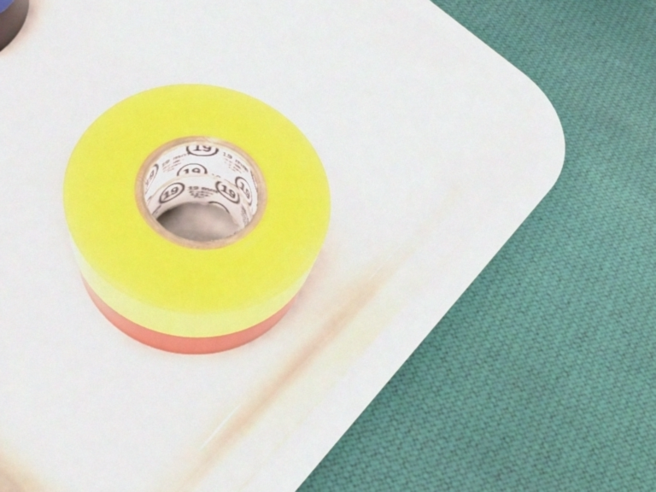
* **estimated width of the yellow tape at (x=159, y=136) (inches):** 2.9
